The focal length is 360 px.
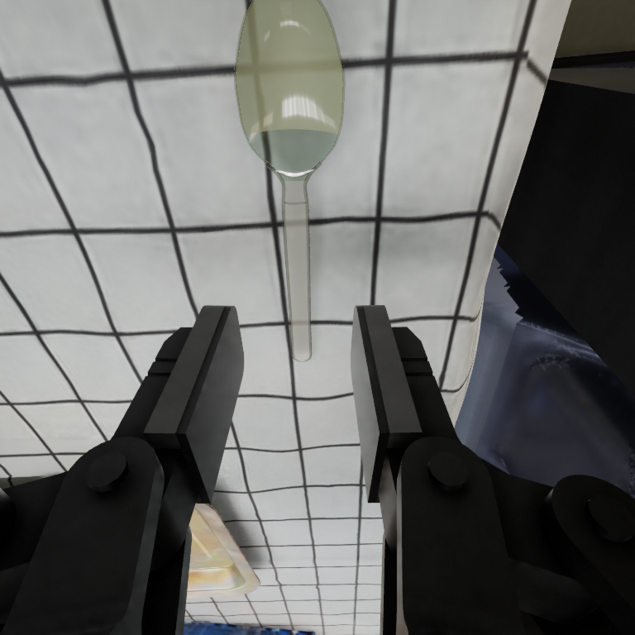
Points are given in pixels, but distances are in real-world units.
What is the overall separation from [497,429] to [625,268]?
0.300 m

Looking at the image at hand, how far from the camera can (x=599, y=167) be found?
9.26 inches

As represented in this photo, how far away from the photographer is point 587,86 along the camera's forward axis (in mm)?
245

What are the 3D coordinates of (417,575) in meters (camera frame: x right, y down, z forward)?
(0.011, 0.029, 0.040)

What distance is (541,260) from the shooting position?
297mm

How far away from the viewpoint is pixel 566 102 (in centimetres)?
26.5

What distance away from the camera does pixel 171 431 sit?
5.6 cm

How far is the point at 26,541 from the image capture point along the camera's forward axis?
0.048 meters

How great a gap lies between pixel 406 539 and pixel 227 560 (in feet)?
1.108

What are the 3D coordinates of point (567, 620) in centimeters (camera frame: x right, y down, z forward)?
(3.5, 4.2, 5.1)

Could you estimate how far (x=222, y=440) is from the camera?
0.076 meters

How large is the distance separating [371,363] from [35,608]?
5.4cm

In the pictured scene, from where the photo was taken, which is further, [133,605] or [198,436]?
[198,436]

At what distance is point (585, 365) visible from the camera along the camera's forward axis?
33.7cm

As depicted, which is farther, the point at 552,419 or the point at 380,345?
the point at 552,419

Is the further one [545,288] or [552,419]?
[552,419]

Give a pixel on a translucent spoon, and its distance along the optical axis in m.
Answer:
(298, 74), 0.104 m

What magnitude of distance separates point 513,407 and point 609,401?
0.401 feet
